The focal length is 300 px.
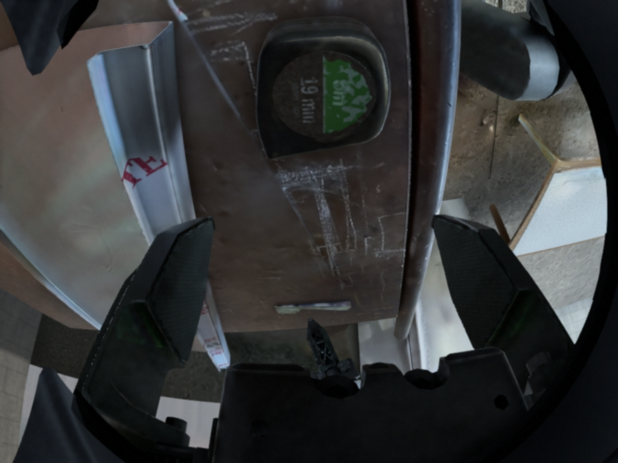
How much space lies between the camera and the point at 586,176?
812mm

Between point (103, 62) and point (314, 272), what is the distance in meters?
0.317

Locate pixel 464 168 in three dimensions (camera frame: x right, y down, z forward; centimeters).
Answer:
(70.2, -28.5, 122.7)

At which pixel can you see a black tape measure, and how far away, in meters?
(299,82), 0.135 meters

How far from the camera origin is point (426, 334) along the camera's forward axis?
1088 millimetres

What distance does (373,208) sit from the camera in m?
0.275

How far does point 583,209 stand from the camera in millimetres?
976

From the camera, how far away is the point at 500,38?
0.208 meters

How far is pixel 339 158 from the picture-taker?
8.89 inches

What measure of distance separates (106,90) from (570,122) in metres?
1.625

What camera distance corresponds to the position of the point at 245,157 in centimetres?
22.3

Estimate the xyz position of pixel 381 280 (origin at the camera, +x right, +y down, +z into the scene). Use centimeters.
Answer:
(9.7, 6.6, 39.8)

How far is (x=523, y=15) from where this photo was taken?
0.197 meters

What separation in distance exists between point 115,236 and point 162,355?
295 mm

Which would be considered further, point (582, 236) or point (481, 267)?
point (582, 236)

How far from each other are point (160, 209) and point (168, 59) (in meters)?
0.105

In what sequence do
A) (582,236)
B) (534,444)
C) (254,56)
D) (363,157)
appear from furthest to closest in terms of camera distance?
1. (582,236)
2. (363,157)
3. (254,56)
4. (534,444)

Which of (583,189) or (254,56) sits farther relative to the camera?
(583,189)
